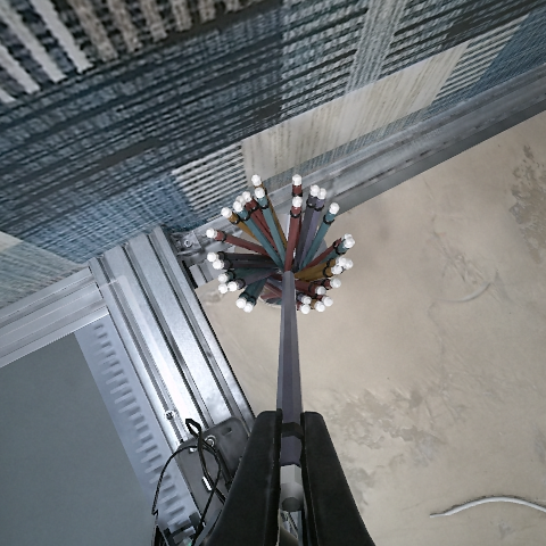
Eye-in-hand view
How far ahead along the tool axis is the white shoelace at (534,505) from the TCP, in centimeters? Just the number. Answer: 14.7
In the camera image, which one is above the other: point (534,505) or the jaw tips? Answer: the jaw tips
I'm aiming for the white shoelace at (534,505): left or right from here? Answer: right
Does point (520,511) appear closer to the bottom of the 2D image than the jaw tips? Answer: yes
